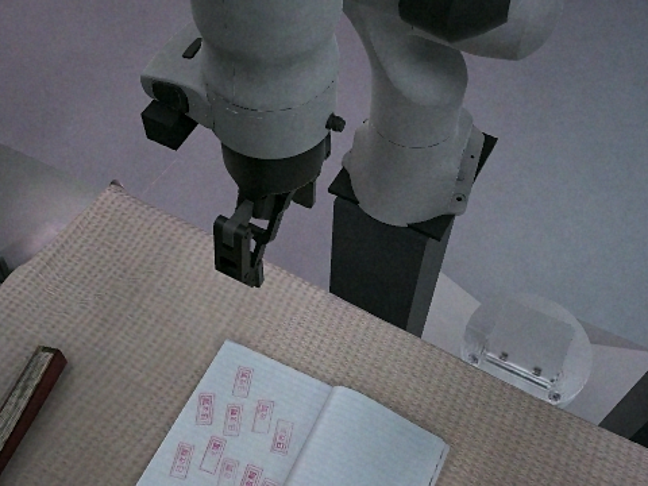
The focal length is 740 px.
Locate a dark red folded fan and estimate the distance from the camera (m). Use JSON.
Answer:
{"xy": [3, 428], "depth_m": 0.807}

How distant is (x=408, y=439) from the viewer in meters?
0.830

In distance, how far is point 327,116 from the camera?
1.569ft

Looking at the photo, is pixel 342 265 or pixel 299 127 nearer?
pixel 299 127

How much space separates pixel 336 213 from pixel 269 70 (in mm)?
629

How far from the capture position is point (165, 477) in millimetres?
802

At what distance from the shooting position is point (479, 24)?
0.435 m

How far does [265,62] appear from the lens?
0.413 meters

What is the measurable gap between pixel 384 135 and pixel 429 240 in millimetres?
183

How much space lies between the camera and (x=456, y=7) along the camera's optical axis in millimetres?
419

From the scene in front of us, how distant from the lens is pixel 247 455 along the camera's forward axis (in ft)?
2.684

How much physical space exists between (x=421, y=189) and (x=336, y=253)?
216 millimetres

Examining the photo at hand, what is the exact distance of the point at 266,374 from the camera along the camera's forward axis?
873 mm

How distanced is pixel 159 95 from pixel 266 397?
457 mm

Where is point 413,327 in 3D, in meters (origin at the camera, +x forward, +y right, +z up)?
(1.286, 0.155, -0.145)

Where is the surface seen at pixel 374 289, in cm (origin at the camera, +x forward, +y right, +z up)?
(115.1, 7.8, -7.2)

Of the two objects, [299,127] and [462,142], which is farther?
[462,142]

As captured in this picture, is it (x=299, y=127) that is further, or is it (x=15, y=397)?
(x=15, y=397)
